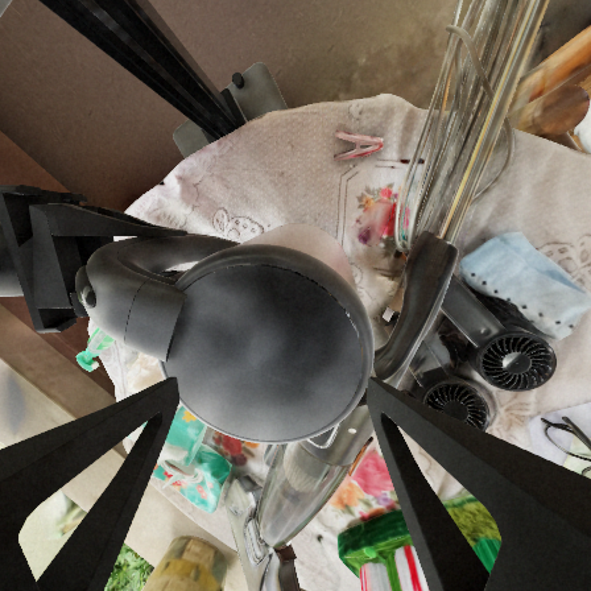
Q1. I need to know: is the surface at (x=360, y=67) nearer the camera than the pink clip at pixel (x=356, y=153) is? Answer yes or no.
A1. No

Q2. Depth of the black eyeglasses at pixel (x=571, y=439) from the viewer?
A2. 364 millimetres

Q3. Range to the surface at (x=492, y=534)?
A3. 428 millimetres

Q4. Could you tell me how far apart the surface at (x=492, y=534) and the pink clip at pixel (x=356, y=153) really are?
A4. 642 millimetres

Q5. Distance of the blue folded cloth at pixel (x=548, y=285) from the lens?
A5. 295 millimetres

Q6. Compared with the black handheld fan at pixel (x=501, y=347), is the surface at (x=261, y=282) farther from the camera? Answer yes or no.
A6. No

